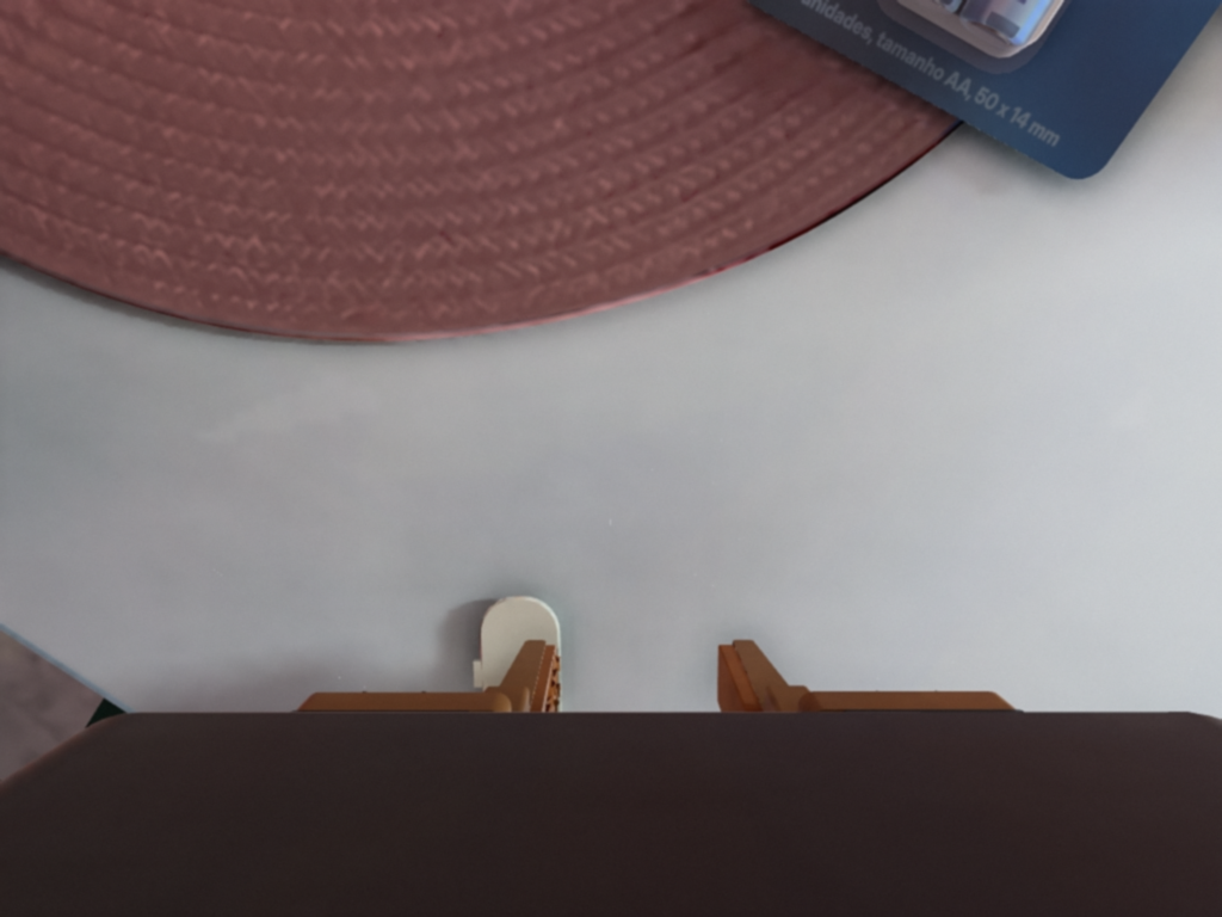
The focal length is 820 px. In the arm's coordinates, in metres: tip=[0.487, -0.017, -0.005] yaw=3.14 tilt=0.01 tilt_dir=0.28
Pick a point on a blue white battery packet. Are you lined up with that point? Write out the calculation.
Blue white battery packet: at (1081, 91)
Spot straight below the gripper: (637, 641)
Offset right in the picture ~ 0.089 m
Offset up in the picture ~ 0.117 m
Picture right, in the arm's axes = (cos(yaw), sin(yaw)) = (cos(3.14), sin(3.14)) = (-1.000, 0.002)
Picture up, in the arm's axes = (-sin(yaw), cos(yaw)) = (-0.002, -1.000)
Move = offset right * picture right + offset up * picture up = 0.089 * (-1.000, 0.002) + 0.117 * (-0.002, -1.000) = (-0.089, -0.117) m
Goal = tip + move = (0.487, -0.017) + (-0.089, -0.117) = (0.398, -0.134) m
Length of the move = sqrt((-0.089)**2 + (-0.117)**2) = 0.147 m
Lined up (within 0.02 m)? 0.147 >= 0.02, so no
